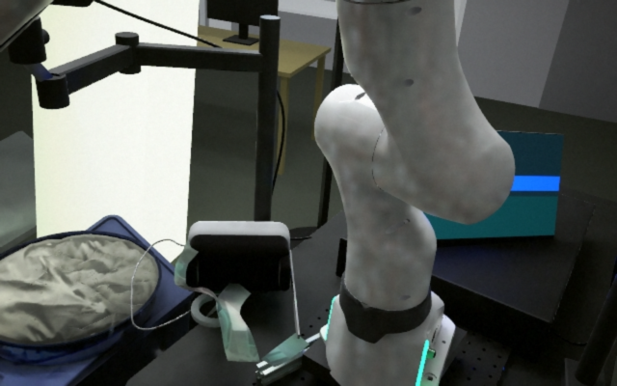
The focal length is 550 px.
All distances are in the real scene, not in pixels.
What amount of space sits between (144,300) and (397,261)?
138.9cm

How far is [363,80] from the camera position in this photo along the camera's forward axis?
535 millimetres

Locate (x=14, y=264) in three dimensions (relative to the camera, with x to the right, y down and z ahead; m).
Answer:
(-1.040, 0.255, 1.953)

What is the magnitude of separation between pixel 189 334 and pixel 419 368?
38.0 centimetres

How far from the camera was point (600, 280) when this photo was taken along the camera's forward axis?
3.654 feet

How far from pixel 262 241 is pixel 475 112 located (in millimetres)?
473

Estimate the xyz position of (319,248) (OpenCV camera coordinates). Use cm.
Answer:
(2.3, 11.5, 113.8)

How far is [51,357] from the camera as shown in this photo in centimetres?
164.2

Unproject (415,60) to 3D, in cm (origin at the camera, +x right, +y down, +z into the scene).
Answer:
(9.7, -12.1, 50.4)

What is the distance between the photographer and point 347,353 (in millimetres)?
734

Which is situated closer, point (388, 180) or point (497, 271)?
point (388, 180)

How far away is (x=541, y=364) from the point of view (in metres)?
0.895

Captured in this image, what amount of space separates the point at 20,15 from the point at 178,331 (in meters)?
1.817

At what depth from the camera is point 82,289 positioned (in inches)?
73.90

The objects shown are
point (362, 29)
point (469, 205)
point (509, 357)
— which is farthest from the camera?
point (509, 357)

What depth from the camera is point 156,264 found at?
198.8cm

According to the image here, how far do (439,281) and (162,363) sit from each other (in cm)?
46.7

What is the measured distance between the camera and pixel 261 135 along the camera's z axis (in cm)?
92.7

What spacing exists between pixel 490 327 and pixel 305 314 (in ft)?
1.019

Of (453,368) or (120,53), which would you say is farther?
(453,368)

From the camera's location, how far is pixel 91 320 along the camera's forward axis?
5.755ft

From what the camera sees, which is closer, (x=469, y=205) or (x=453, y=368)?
(x=469, y=205)

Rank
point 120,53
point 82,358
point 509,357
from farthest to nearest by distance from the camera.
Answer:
1. point 82,358
2. point 509,357
3. point 120,53
